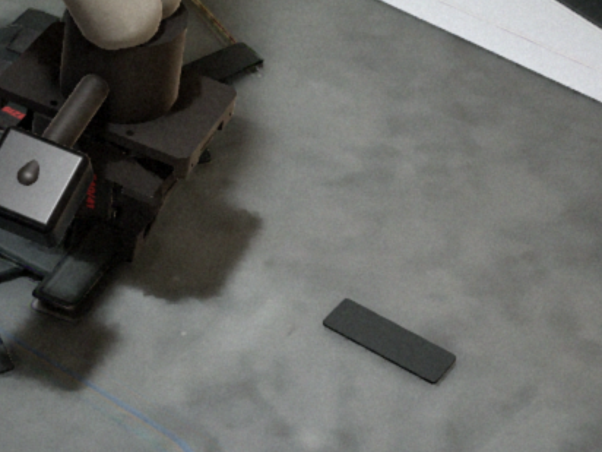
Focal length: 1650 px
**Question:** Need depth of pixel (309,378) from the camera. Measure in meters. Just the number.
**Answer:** 0.818

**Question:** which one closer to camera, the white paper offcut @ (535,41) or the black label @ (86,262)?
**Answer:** black label

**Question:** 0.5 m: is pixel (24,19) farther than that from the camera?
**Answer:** yes

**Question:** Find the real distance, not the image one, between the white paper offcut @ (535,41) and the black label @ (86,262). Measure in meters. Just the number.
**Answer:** 0.346

